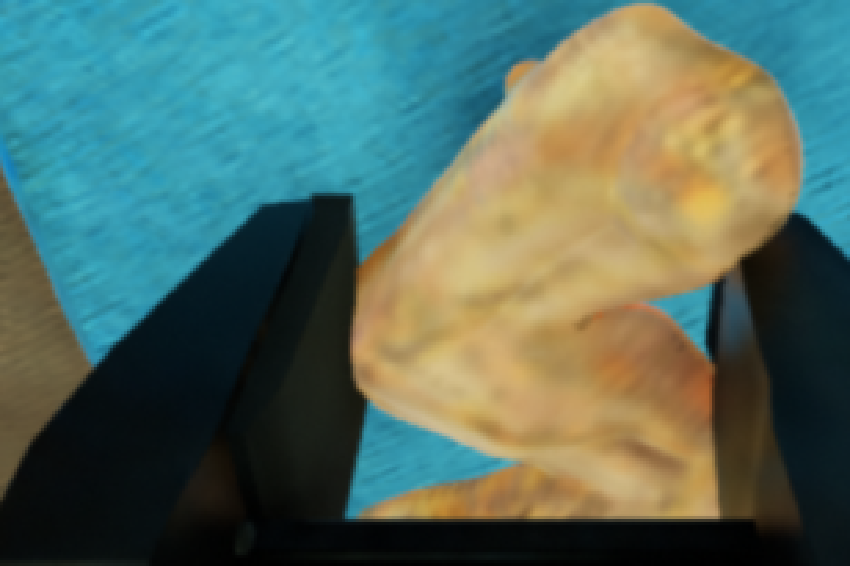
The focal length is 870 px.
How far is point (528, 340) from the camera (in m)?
0.09
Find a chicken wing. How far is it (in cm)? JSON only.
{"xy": [616, 194], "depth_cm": 8.0}
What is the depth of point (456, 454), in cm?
15.9
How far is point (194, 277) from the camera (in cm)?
7.9
